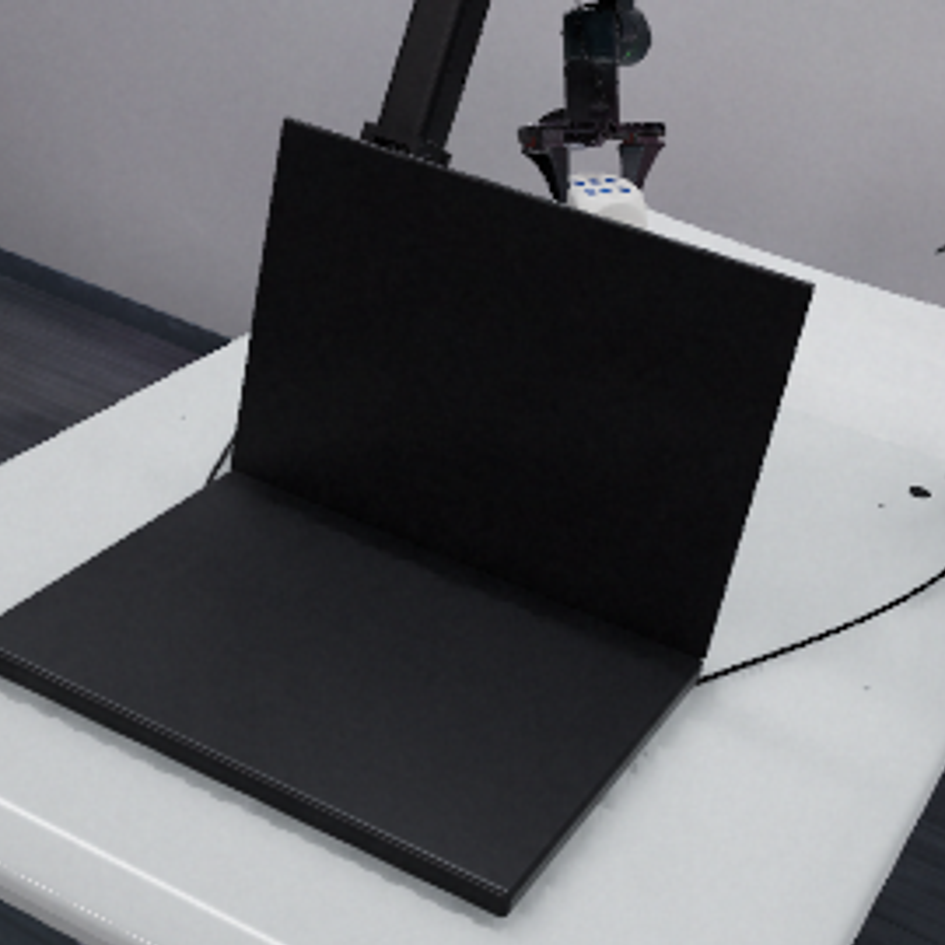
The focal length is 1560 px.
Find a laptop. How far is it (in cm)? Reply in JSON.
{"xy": [421, 558], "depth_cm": 106.3}
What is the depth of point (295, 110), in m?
2.548
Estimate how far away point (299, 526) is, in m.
1.075
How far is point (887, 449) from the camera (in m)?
1.321
